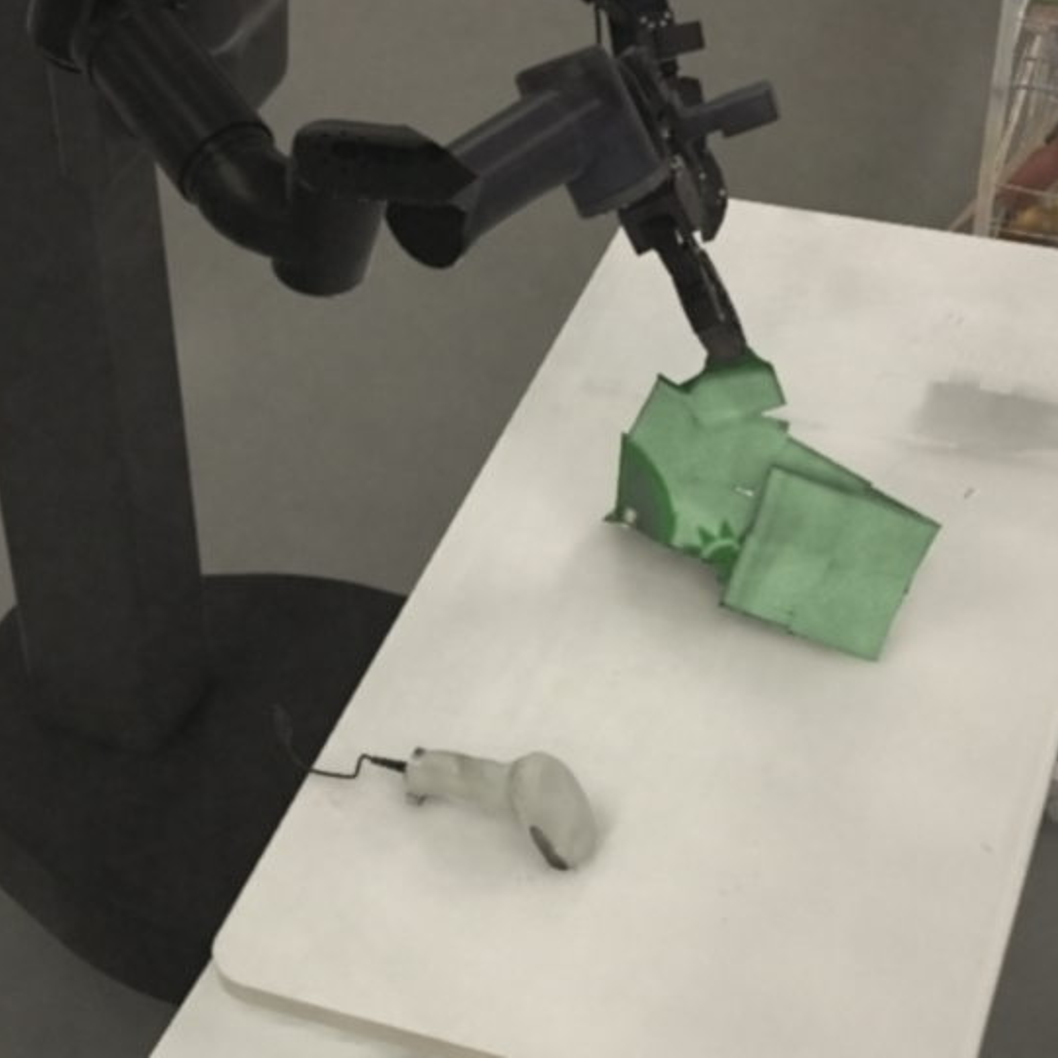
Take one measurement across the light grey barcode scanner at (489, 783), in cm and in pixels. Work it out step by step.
Actual span ≈ 17.0 cm
Edges: (413, 749), (599, 832)
Apparent span = √((599 - 413)² + (832 - 749)²) = 204 px
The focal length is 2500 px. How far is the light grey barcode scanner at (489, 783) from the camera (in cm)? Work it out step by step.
Depth = focal length × actual span / apparent span = 2500 × 17.0 / 204 = 208.3 cm
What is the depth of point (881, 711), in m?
2.187
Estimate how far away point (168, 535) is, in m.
2.709
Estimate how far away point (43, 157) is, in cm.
233.5
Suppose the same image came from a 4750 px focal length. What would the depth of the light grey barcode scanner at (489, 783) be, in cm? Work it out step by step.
Depth = focal length × actual span / apparent span = 4750 × 17.0 / 204 = 395.8 cm
